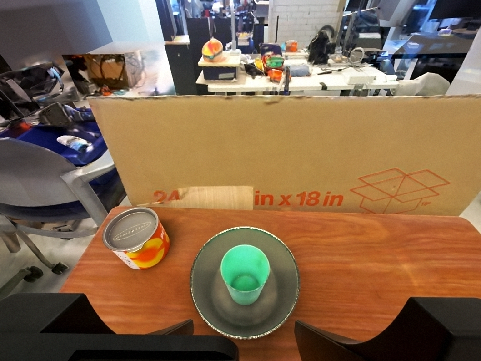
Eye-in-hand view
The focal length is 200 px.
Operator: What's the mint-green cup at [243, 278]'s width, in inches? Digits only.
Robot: 1.9
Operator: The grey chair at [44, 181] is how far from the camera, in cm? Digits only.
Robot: 55.2
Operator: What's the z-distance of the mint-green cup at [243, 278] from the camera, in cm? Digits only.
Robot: 25.1
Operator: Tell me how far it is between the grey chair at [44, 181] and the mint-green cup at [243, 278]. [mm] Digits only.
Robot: 656
